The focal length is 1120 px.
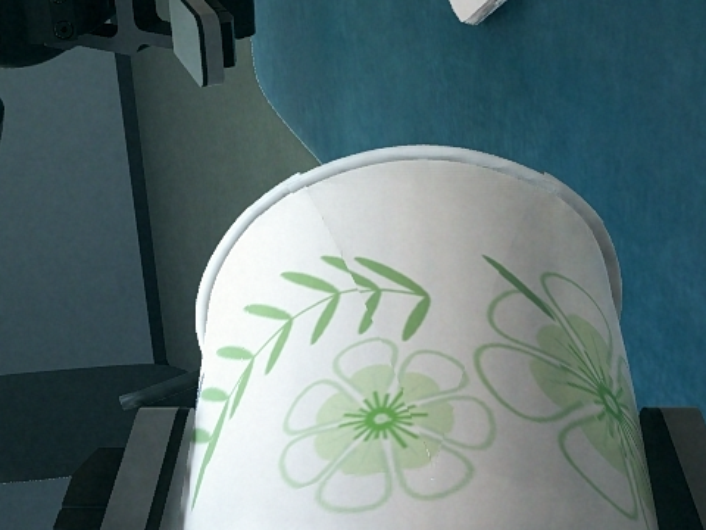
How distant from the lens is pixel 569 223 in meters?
0.163

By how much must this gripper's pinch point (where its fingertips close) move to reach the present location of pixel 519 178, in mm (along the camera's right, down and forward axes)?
(16, -40, 15)

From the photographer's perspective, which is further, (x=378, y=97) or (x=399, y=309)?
(x=378, y=97)

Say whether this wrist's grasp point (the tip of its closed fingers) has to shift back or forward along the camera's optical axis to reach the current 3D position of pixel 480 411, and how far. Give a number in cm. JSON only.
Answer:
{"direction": "back", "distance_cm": 3.4}

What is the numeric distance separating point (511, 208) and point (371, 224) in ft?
0.069

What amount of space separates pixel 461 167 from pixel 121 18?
24.0cm

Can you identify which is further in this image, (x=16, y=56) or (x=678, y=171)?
(x=16, y=56)

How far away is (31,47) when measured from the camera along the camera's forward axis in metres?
0.422

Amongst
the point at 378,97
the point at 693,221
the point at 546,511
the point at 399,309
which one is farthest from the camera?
the point at 378,97

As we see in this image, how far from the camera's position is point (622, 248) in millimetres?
424

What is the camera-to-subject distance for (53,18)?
366mm

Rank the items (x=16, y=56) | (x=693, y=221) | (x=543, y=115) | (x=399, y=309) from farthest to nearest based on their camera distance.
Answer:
(x=543, y=115), (x=16, y=56), (x=693, y=221), (x=399, y=309)

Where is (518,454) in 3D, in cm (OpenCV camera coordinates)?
(1.7, 1.9, 11.2)

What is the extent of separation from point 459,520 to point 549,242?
0.059 meters

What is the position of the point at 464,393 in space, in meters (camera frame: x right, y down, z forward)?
(0.012, 0.014, 0.118)

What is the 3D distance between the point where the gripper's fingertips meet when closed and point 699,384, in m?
0.271

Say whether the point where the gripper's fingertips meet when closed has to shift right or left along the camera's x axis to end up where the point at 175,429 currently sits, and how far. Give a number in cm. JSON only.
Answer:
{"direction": "left", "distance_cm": 3.1}

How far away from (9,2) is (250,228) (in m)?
0.227

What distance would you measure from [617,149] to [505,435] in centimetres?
31.8

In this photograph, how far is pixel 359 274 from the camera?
0.459 feet

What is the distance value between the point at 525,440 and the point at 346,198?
0.056 meters

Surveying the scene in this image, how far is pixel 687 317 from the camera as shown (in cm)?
39.3

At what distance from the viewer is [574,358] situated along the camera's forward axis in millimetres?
132

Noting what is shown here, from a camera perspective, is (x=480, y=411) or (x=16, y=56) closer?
(x=480, y=411)

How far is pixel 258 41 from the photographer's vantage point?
2.783 ft

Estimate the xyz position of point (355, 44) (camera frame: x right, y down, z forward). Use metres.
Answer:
(0.001, -0.129, 0.653)

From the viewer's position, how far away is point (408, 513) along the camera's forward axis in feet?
0.340
